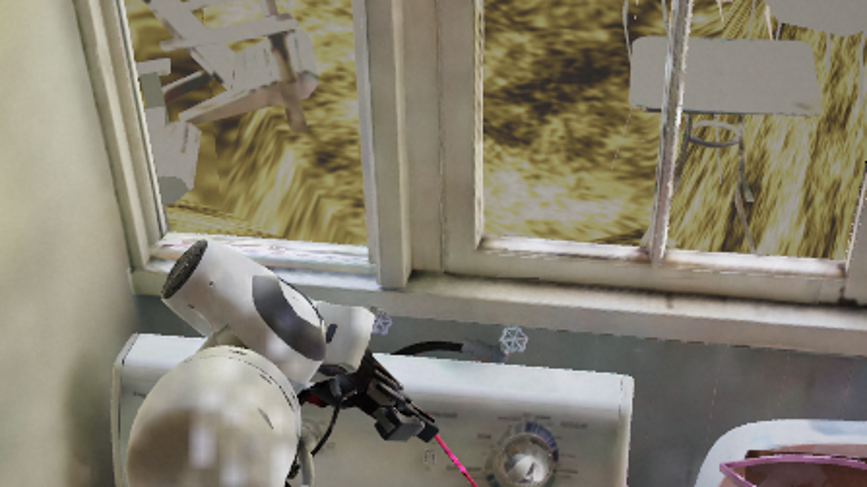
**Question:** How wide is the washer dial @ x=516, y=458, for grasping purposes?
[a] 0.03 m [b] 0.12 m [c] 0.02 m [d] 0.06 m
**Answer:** d

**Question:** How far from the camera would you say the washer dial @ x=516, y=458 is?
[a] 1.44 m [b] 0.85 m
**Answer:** a

